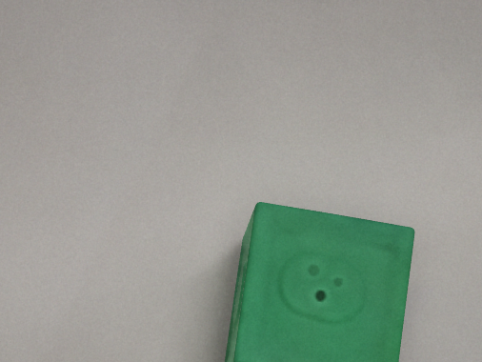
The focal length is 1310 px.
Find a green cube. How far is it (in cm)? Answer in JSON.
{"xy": [341, 289], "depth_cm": 42.9}
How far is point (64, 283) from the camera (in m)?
0.47
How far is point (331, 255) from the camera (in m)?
0.43
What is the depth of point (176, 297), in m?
0.48
